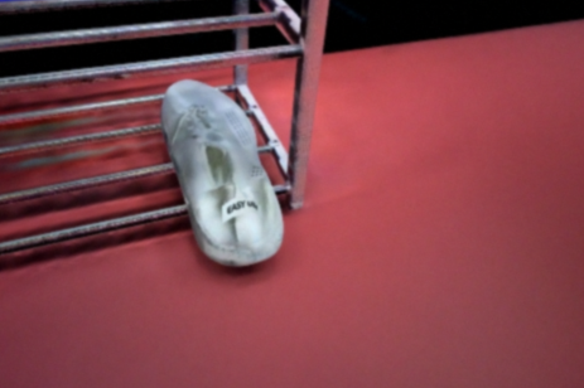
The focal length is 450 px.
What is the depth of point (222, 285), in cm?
42.0
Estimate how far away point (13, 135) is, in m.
0.570
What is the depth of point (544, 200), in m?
0.528
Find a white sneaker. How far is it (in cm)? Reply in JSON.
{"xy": [207, 134], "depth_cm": 45.9}
